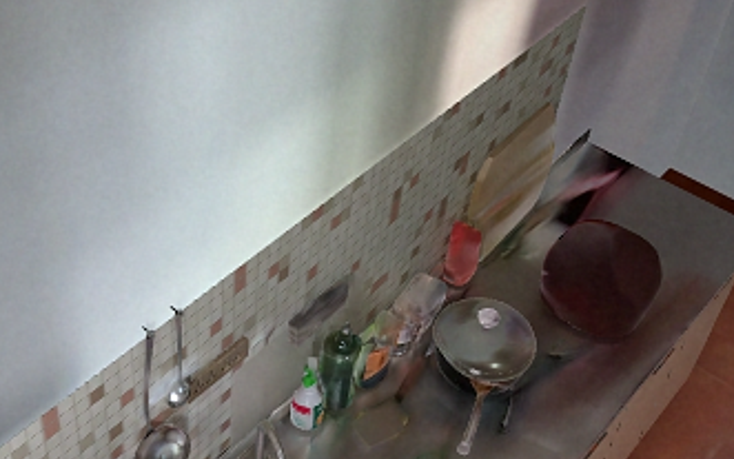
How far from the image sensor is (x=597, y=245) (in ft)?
9.287

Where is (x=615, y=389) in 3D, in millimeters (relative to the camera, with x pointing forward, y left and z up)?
(2730, -620, -399)

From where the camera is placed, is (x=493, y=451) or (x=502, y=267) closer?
(x=493, y=451)

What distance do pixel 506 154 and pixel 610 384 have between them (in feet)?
2.121

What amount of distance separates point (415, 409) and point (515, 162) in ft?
2.431

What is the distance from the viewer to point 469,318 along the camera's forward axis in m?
2.656

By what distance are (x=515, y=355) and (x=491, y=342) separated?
65 millimetres

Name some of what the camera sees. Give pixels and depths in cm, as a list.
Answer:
- black pan (464, 382): 261.8 cm
- dark red cooker (595, 289): 275.1 cm
- wooden chopping board (500, 211): 296.4 cm
- green soap bottle (347, 351): 244.4 cm
- pan lid (466, 331): 262.6 cm
- hanging steel ladle (167, 446): 212.6 cm

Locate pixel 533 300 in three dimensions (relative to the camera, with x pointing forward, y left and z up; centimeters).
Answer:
(292.9, -44.6, -19.1)

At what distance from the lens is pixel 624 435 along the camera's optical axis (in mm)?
3087

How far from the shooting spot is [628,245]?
9.345 feet

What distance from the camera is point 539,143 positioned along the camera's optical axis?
9.934 feet

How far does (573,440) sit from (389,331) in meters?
0.512

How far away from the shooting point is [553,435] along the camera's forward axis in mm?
2604

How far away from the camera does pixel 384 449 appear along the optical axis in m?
2.526

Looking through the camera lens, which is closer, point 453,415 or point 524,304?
point 453,415

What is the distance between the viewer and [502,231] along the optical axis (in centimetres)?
304.9

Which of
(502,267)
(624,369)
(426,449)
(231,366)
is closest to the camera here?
(231,366)
